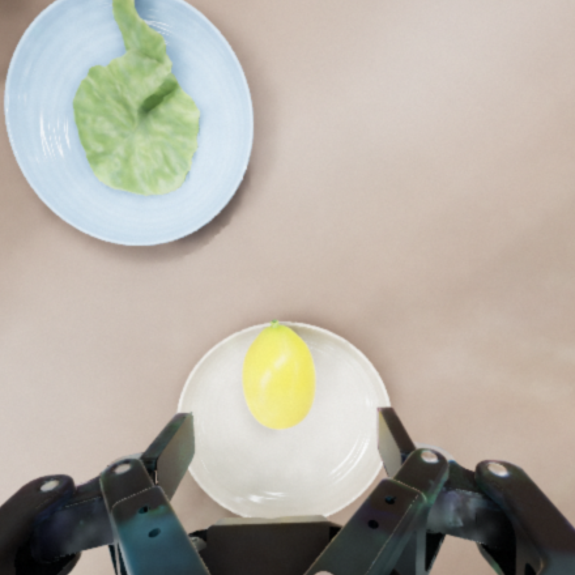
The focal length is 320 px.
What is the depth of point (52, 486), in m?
0.093
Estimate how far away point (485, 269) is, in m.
0.307
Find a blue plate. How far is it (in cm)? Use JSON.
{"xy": [34, 82], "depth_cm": 26.3}
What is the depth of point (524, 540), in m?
0.076
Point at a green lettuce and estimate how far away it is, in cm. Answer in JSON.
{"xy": [143, 116], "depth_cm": 27.7}
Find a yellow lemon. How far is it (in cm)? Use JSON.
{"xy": [264, 370], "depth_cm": 24.6}
